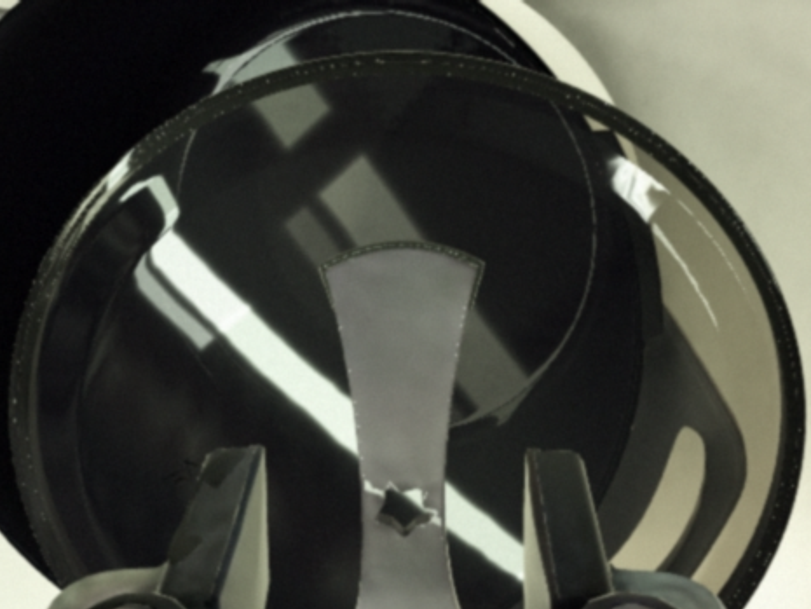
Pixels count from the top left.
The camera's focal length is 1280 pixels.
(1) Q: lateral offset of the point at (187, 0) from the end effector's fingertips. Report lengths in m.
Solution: left 0.039 meters
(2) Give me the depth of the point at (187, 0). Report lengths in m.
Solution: around 0.227 meters
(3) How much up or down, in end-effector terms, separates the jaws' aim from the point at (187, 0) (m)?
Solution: up 0.058 meters
